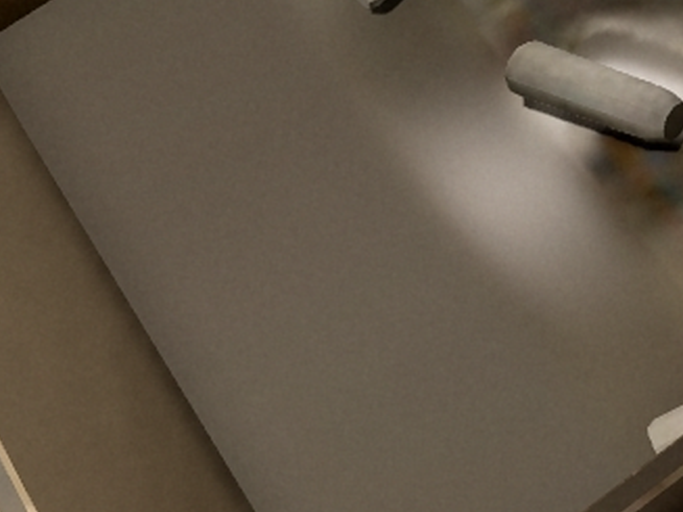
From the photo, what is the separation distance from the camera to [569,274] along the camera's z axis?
0.954 ft

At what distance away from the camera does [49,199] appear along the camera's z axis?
31.8 centimetres

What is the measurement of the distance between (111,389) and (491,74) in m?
0.06

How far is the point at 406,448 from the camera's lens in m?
0.29

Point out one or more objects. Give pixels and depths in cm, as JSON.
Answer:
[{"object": "wall plug", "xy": [621, 95], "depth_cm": 29.1}]

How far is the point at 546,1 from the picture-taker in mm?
310

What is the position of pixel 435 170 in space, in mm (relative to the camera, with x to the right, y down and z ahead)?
(11, -10, 305)

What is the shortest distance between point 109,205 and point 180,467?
48 mm

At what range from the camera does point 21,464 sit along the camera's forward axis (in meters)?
0.24

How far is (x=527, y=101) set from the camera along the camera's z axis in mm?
304

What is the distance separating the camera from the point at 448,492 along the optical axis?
0.28 meters

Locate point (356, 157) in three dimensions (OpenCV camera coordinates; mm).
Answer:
(2, -11, 310)

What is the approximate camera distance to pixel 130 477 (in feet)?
0.87
